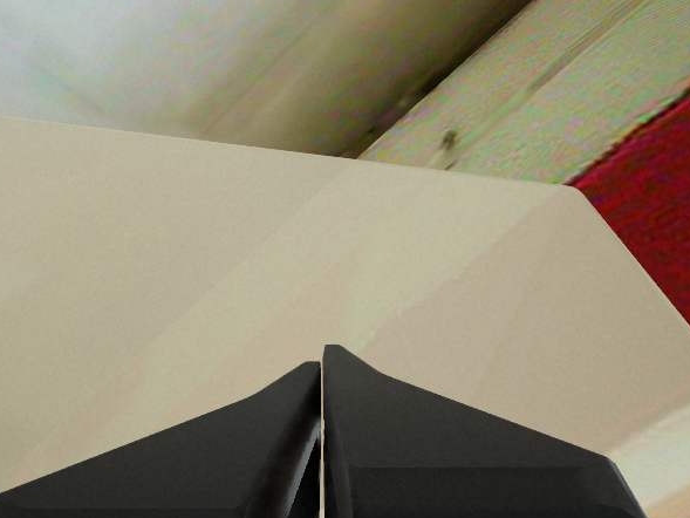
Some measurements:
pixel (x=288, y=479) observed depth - 0.071 m.
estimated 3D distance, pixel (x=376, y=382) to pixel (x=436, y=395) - 0.010 m.
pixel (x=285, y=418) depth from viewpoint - 0.074 m.
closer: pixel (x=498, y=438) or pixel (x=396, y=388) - Pixel (x=498, y=438).
